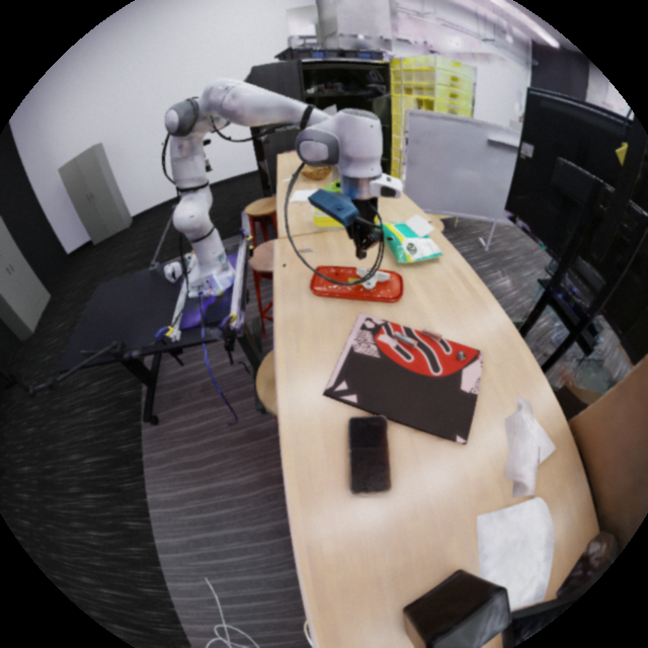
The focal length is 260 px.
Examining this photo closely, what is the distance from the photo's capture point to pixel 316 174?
3.900 feet

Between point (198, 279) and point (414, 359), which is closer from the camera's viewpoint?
point (414, 359)

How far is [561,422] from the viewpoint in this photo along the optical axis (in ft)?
1.18

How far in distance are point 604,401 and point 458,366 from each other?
1.086ft

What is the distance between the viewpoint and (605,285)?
0.62 m

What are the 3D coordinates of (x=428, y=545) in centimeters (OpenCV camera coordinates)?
(16.5, 34.8, 27.7)

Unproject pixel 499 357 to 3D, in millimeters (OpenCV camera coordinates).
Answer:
(395, 76, 486)

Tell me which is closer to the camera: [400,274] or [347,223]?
[347,223]

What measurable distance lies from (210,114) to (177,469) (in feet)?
5.53

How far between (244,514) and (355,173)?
1.49 metres

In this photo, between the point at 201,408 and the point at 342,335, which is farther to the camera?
the point at 201,408

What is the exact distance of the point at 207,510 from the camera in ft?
3.44

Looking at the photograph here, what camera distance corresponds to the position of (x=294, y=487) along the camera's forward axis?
1.197 feet

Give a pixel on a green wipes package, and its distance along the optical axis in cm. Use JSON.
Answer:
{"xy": [418, 244], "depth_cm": 70.6}

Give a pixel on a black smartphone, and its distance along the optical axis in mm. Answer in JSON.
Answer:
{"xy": [375, 471], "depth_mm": 362}

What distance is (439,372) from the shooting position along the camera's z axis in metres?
0.47

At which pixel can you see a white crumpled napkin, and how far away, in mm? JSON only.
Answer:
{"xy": [540, 447], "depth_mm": 338}

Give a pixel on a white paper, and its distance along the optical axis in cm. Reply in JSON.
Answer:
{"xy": [507, 546], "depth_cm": 23.9}

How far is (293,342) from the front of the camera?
1.837 ft

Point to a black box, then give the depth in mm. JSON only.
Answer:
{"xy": [458, 581], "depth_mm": 203}

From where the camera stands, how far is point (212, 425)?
139.1 centimetres

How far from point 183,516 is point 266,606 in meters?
0.67
